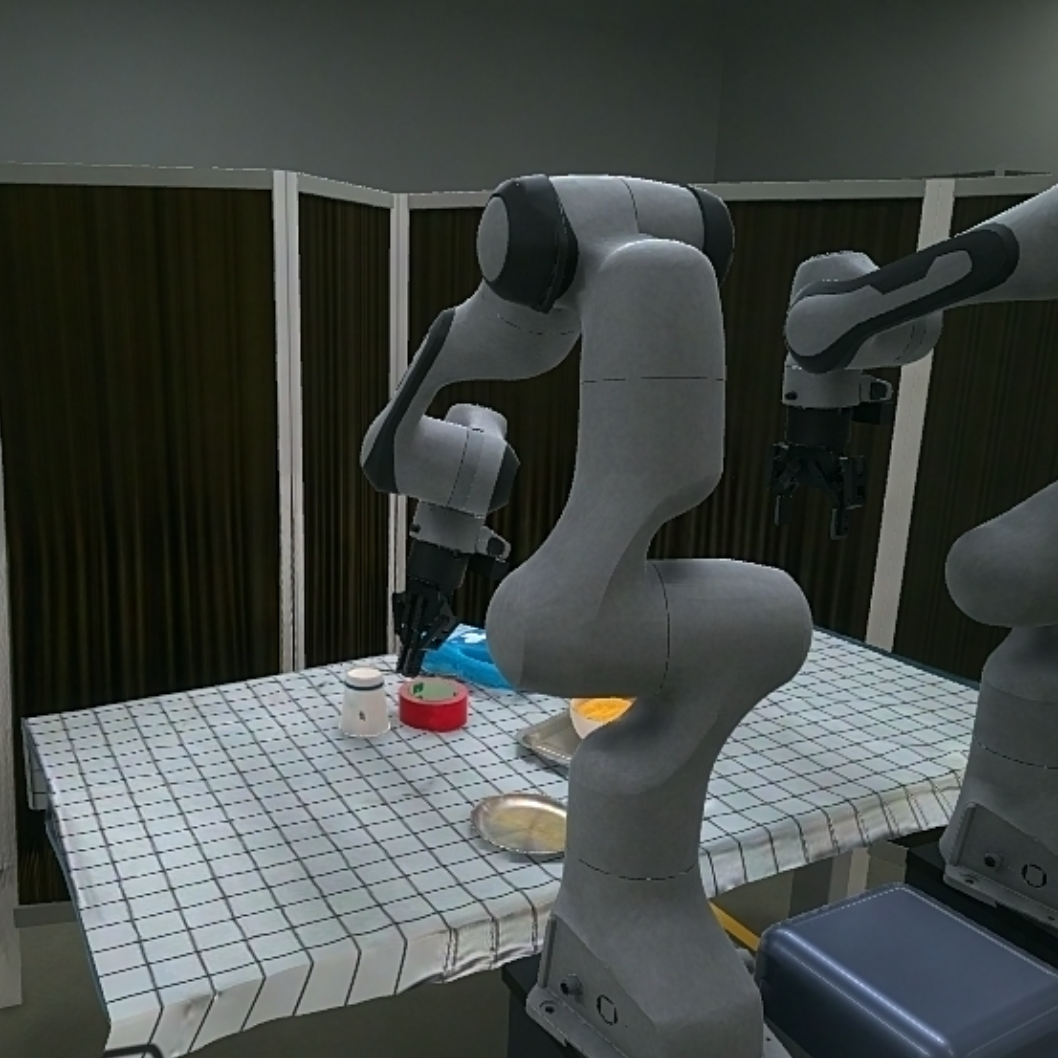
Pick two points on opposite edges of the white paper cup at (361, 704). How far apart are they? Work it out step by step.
Actual size ≈ 10.2 cm
Edge pixels: (356, 665), (366, 738)
Apparent size = √((366 − 356)² + (738 − 665)²) = 74 px
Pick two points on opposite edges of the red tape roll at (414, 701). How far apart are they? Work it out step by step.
Actual size ≈ 9.8 cm
Edge pixels: (398, 705), (468, 705)
Apparent size = 468 − 398 = 70 px
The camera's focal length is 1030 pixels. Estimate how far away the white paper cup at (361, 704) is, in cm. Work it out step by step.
Distance = focal length × actual size ÷ apparent size = 1030 × 10.2 ÷ 74 = 142.0 cm
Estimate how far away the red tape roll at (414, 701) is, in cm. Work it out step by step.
Distance = focal length × actual size ÷ apparent size = 1030 × 9.8 ÷ 70 = 144.2 cm
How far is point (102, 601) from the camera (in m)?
1.770
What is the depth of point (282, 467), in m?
1.785
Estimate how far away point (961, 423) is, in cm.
186.2
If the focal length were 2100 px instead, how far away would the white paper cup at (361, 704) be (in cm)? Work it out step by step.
Distance = focal length × actual size ÷ apparent size = 2100 × 10.2 ÷ 74 = 289.5 cm
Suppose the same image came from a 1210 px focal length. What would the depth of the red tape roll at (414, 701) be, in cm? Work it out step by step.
Distance = focal length × actual size ÷ apparent size = 1210 × 9.8 ÷ 70 = 169.4 cm
